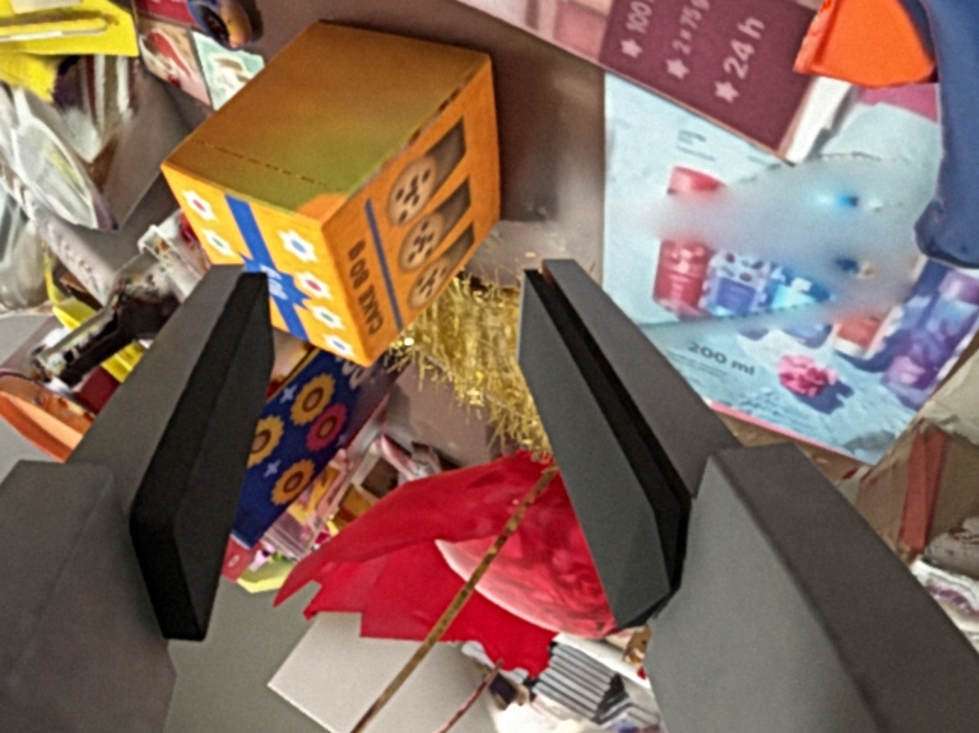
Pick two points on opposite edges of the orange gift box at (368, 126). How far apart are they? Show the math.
Actual span: about 12.6 cm
Endpoints: (285, 47), (484, 237)
Span in pixels = sqrt((484 - 285)^2 + (237 - 47)^2) = 275 px
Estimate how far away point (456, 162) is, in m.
0.27
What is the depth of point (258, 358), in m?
0.07
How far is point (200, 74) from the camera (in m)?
0.39
